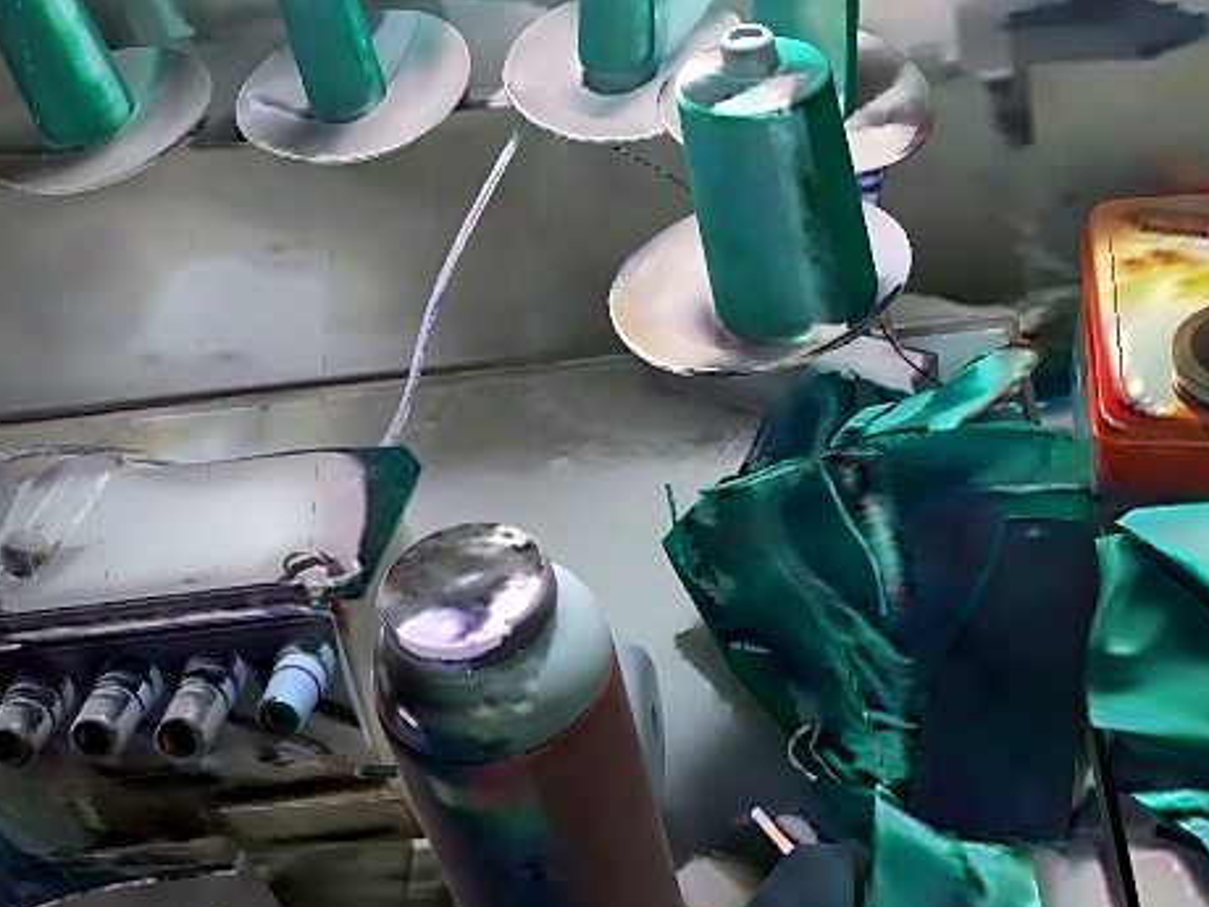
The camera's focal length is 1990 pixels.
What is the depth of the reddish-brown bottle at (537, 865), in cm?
72.8
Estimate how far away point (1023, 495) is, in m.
1.006
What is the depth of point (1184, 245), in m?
1.069
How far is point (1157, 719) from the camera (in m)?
0.903
